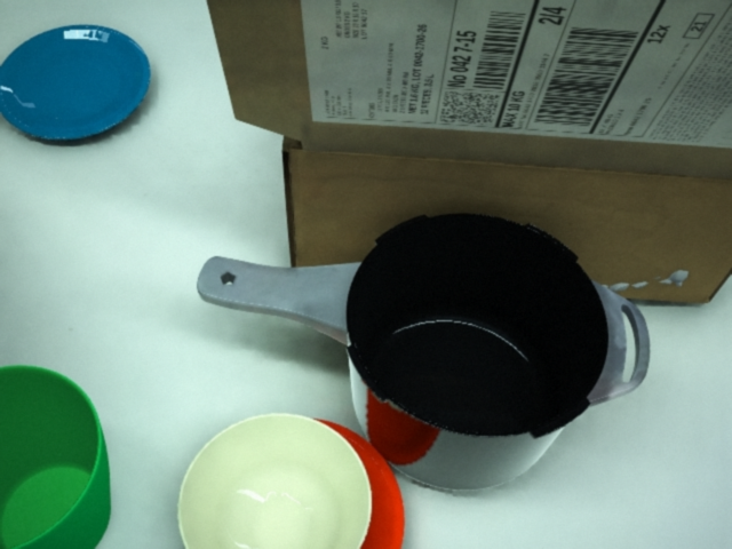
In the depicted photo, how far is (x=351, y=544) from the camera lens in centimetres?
34.5

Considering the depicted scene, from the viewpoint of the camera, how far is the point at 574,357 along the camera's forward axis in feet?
1.267

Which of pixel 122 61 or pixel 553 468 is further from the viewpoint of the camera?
pixel 122 61

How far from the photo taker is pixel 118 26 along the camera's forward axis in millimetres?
573

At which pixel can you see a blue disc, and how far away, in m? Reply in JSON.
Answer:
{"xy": [50, 79], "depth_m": 0.532}

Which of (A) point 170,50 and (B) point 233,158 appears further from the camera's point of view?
(A) point 170,50

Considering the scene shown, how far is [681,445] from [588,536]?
7.3 cm

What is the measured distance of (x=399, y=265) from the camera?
39.9 centimetres

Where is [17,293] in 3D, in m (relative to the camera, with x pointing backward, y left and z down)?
(-0.446, 0.193, 0.010)

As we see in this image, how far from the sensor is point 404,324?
440 mm

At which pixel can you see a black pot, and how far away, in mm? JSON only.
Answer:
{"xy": [444, 293], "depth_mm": 433}

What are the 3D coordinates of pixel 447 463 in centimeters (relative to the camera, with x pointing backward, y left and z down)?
(-35.2, -3.6, 8.3)

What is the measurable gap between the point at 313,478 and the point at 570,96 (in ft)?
0.682

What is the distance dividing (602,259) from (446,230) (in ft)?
0.298

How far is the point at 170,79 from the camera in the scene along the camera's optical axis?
21.46 inches

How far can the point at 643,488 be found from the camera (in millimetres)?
398

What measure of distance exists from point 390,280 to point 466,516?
12.0 centimetres

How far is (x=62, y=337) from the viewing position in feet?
1.415

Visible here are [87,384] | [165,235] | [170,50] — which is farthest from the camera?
[170,50]
